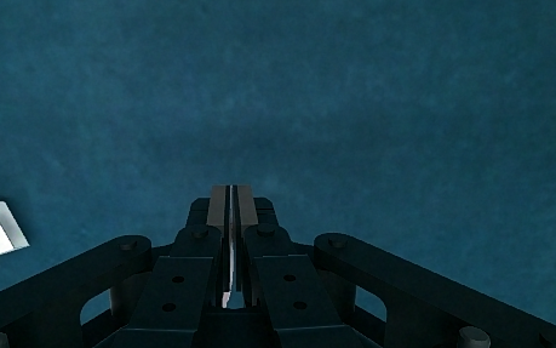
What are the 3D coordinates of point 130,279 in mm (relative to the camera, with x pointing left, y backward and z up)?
(37, -105, -26)

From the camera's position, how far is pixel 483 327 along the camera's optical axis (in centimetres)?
8.5

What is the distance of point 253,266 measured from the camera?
9.7cm

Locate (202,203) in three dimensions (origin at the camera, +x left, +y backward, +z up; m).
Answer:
(0.026, -0.149, -0.010)

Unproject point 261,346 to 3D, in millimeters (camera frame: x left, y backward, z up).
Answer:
(3, -78, -31)

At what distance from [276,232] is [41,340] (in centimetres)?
6.1

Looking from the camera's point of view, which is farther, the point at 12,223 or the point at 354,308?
the point at 12,223

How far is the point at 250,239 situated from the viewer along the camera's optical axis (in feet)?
0.37

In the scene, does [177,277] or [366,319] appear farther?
[366,319]

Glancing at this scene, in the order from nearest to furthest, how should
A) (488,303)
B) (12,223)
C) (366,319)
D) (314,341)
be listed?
(314,341), (488,303), (366,319), (12,223)

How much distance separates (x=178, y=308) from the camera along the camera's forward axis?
7.7cm

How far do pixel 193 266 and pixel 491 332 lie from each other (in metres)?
0.06

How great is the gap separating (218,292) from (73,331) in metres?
0.04

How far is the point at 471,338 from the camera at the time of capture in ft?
0.27

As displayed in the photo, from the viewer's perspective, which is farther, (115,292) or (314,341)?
(115,292)

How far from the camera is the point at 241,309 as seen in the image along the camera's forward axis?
3.50 inches

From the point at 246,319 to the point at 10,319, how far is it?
4.5 centimetres

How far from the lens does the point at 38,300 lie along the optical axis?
0.278 feet

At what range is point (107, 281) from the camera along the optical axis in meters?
0.10

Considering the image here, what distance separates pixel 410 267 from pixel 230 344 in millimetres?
48

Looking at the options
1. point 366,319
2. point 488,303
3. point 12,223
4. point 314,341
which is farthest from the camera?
point 12,223

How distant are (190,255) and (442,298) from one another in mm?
56

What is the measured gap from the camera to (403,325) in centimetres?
9.7
